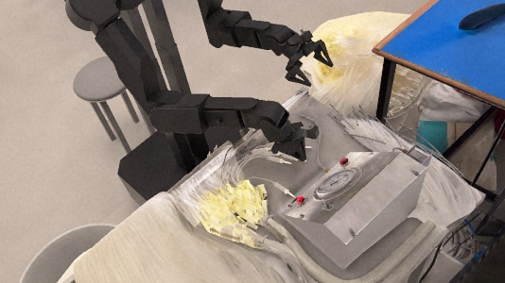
Width across the metal pressure tester near 375,196, please. Use a full sentence. Answer: The real-world width of the metal pressure tester near 375,196 is close to 21.5 centimeters.
What's your best estimate of how long the metal pressure tester near 375,196 is? Use a full sentence. Answer: The longest visible dimension of the metal pressure tester near 375,196 is 32.9 centimeters.
